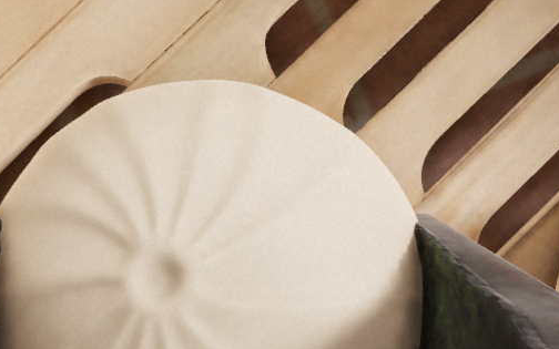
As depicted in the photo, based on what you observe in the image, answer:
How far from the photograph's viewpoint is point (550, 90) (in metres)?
0.156

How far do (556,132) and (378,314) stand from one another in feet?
0.216

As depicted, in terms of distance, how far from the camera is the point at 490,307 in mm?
88

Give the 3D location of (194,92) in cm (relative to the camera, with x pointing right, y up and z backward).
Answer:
(-0.9, 0.9, -10.8)

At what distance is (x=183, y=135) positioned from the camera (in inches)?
4.00

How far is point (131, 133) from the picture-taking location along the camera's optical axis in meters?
0.102

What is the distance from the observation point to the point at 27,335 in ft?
0.325

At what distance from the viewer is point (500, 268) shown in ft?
0.322

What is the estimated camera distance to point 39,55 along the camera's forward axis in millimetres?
149

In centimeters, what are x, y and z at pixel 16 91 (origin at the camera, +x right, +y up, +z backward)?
(-3.9, 1.2, -14.8)

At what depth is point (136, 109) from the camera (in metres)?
0.106

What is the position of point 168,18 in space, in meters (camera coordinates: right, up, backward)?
(-0.017, 0.023, -0.152)

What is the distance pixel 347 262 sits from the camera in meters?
0.100
